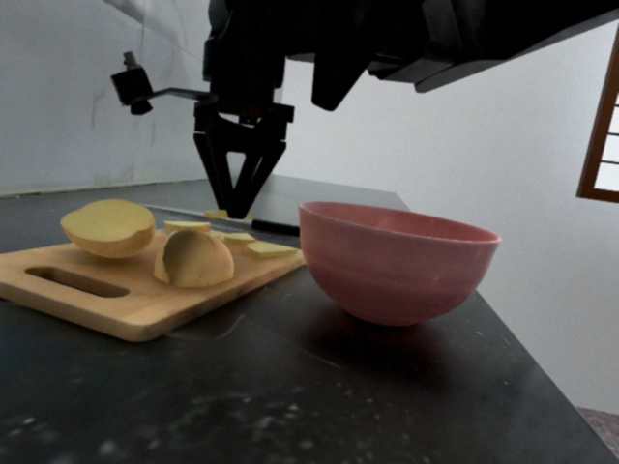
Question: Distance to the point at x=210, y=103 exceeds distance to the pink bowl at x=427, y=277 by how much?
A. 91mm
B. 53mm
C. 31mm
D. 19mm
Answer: A

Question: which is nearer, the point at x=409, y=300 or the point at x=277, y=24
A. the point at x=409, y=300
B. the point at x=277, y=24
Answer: B

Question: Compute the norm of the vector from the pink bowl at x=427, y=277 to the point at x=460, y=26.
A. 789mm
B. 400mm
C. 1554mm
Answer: B

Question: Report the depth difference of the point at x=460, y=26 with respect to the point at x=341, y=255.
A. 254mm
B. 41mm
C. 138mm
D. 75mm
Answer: A

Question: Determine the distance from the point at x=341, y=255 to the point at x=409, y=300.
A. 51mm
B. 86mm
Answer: A

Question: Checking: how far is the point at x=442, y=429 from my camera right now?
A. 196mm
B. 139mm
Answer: A

